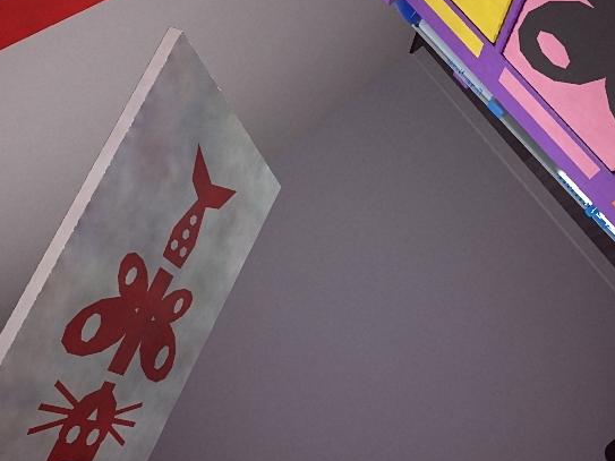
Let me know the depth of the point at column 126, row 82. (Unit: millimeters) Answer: It's about 1306 millimeters away.
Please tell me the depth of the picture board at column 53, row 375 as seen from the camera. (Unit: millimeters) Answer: Roughly 215 millimeters.
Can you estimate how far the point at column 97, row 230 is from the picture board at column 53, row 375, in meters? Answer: My estimate is 0.041 meters.
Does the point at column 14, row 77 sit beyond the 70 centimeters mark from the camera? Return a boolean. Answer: True
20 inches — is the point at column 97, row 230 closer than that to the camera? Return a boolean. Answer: True
